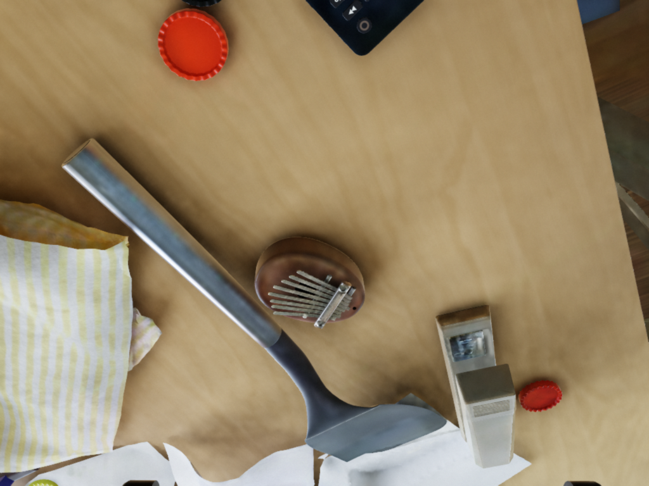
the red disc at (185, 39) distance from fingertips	20.3cm
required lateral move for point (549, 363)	right
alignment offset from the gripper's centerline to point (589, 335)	right by 18.2cm; down by 14.1cm
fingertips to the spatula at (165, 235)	19.8cm
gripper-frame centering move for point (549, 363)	right by 16.0cm; down by 17.1cm
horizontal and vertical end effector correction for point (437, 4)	right by 4.5cm; up by 8.0cm
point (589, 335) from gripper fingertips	31.4cm
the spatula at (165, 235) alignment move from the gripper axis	left by 9.5cm; down by 3.5cm
